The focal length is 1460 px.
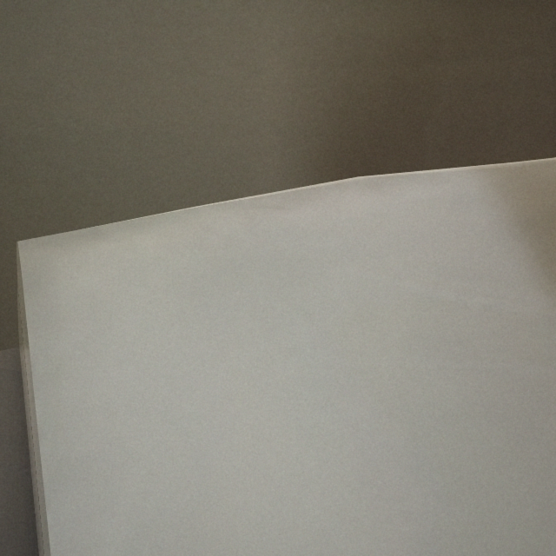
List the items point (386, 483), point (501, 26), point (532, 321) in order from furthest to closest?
1. point (501, 26)
2. point (532, 321)
3. point (386, 483)

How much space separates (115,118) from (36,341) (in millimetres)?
396

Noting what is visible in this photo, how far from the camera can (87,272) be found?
37.4 cm

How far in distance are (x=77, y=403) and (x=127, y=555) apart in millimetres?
51

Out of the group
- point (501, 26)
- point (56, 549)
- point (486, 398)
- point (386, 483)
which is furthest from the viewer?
point (501, 26)

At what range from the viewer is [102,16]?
0.700 metres

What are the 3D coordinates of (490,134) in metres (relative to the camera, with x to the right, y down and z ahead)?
(0.114, -0.077, 0.783)

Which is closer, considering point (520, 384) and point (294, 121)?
point (520, 384)

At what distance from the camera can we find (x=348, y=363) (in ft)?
1.148

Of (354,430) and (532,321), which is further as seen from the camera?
(532,321)

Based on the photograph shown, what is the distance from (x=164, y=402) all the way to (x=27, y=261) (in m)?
0.072

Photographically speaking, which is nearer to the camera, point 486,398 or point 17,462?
point 486,398

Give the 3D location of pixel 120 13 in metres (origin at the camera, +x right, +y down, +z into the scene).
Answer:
(-0.076, -0.127, 0.701)

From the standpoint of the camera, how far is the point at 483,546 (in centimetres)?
30.0

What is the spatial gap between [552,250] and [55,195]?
1.282 feet

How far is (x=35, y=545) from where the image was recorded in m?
0.348

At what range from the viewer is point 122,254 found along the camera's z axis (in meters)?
0.383

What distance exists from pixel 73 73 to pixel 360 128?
154 mm

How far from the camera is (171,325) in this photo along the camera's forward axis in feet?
1.166

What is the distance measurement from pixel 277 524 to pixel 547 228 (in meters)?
0.156

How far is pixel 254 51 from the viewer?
0.727m

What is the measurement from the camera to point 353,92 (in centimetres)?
75.2

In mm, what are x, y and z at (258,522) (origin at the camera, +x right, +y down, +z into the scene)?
(-4, 50, 296)
